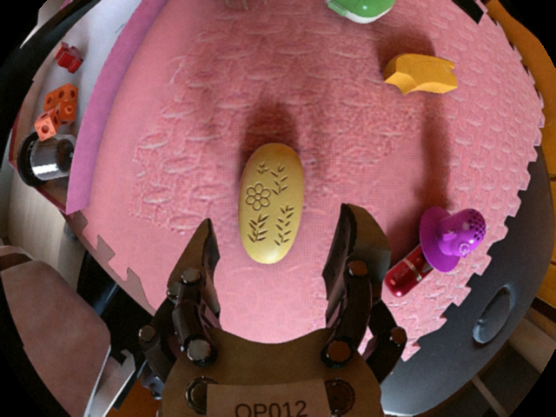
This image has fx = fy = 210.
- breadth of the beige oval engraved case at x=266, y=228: 4 centimetres
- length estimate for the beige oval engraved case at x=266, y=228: 8 centimetres
